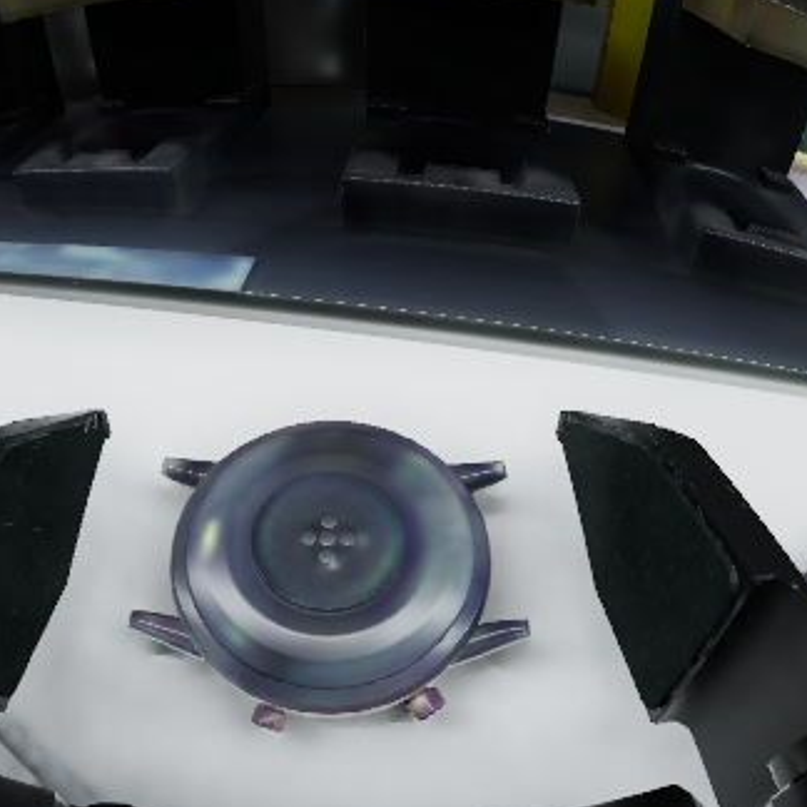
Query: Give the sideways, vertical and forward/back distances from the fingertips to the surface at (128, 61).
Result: 8 centimeters to the left, 8 centimeters up and 12 centimeters forward
